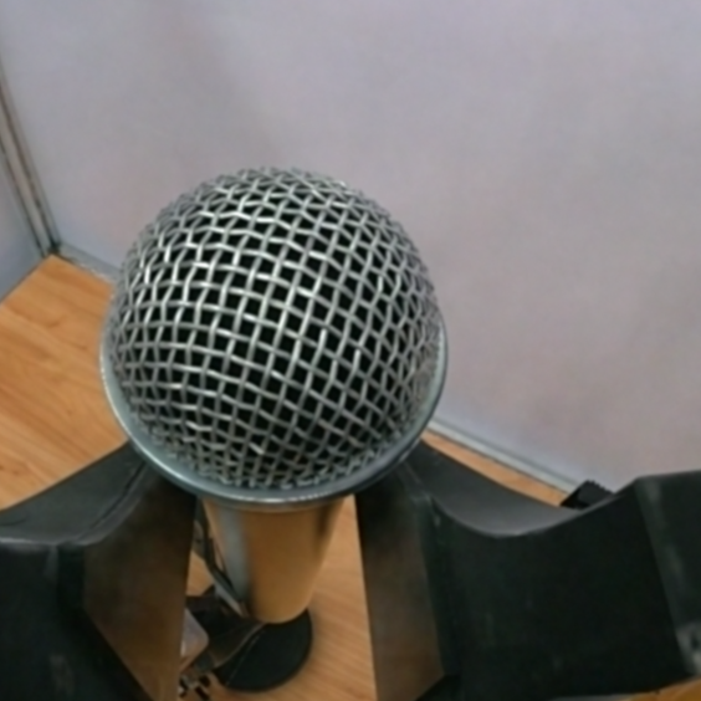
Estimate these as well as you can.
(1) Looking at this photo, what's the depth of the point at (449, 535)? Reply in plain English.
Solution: The camera depth at the point at (449, 535) is 75 millimetres.
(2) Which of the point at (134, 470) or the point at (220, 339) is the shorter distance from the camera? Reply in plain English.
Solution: Comparing how far the point at (134, 470) and the point at (220, 339) are from the camera, the nearer is the point at (220, 339).
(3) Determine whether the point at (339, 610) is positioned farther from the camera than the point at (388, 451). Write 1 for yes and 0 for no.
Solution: 1
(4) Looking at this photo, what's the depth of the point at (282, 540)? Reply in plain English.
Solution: Measured from the camera, the point at (282, 540) is 131 millimetres away.
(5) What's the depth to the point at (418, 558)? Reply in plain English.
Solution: In this image, the depth of the point at (418, 558) is roughly 80 millimetres.
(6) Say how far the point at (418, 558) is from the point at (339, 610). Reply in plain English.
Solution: The real-world distance between the point at (418, 558) and the point at (339, 610) is approximately 499 millimetres.
